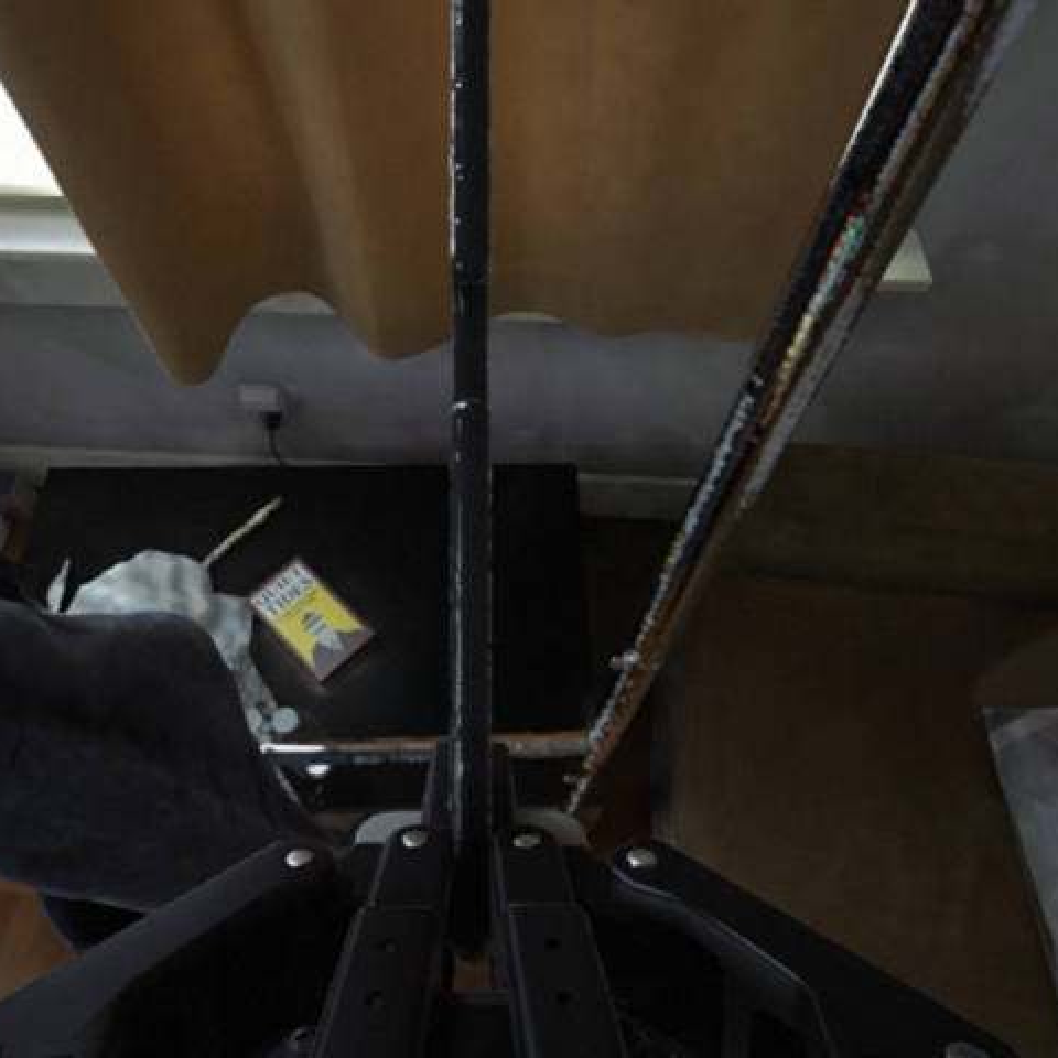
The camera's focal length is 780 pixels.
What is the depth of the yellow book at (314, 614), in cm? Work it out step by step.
True size ≈ 10.3 cm
Opposite edges: (284, 643), (335, 595)
Apparent size = √((335 - 284)² + (643 - 595)²) = 70 px
Depth = focal length × true size / apparent size = 780 × 10.3 / 70 = 114.8 cm
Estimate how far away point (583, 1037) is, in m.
0.09
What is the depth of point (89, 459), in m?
1.73
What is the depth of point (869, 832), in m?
1.01
